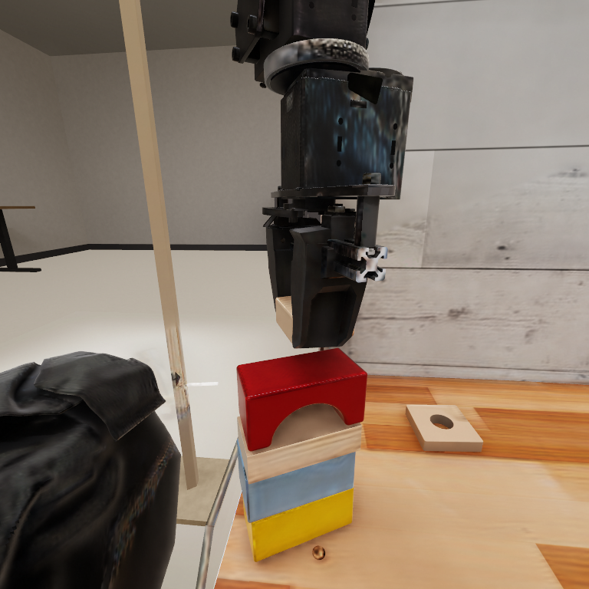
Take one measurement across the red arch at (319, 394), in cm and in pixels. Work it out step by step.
Physical span: about 6.4 cm
Edges: (238, 409), (366, 386)
Span in the image = sqrt((366 - 238)^2 + (409 - 386)^2) = 130 px
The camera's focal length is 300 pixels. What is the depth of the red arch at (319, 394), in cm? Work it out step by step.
Distance from the camera = focal length * physical span / span in the image = 300 * 6.4 / 130 = 14.8 cm
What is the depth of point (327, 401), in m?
0.145
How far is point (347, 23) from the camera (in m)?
0.106
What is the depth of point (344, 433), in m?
0.153
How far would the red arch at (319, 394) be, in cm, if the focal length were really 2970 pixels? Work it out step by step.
Distance from the camera = focal length * physical span / span in the image = 2970 * 6.4 / 130 = 146.2 cm
